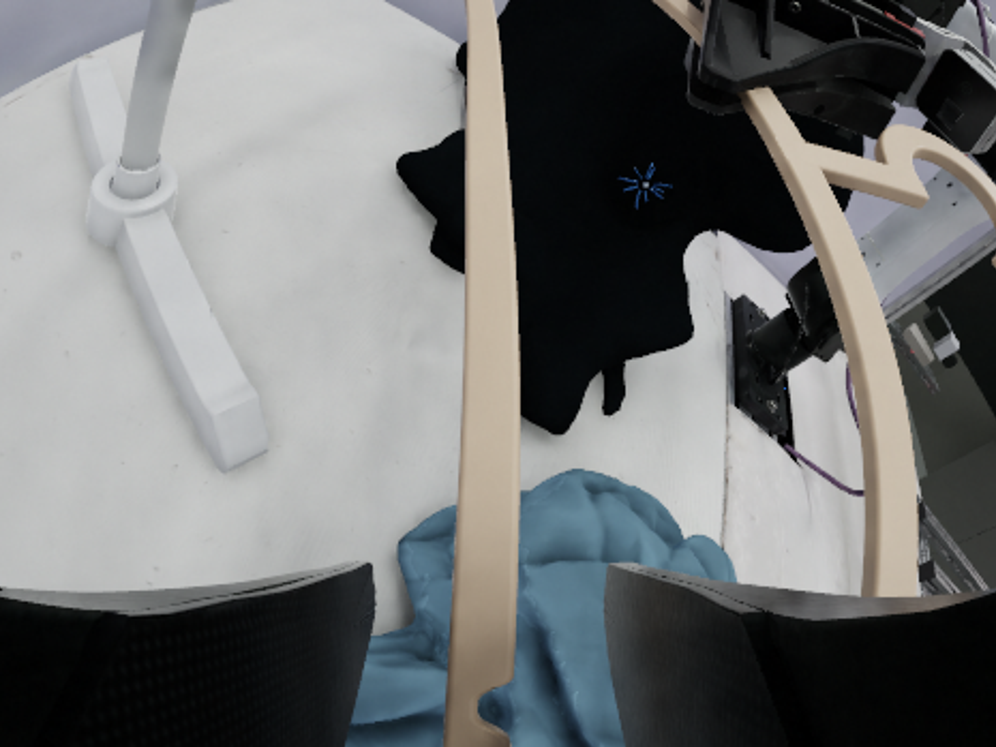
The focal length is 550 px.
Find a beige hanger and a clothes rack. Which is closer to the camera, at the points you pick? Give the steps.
Beige hanger: pixel (485, 349), depth ≈ 10.6 cm
Clothes rack: pixel (163, 294), depth ≈ 25.0 cm
Compare the depths: 10.6 < 25.0
Closer to the camera: beige hanger
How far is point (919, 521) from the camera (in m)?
0.728
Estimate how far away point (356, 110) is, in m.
0.451
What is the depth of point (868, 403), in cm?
10.7
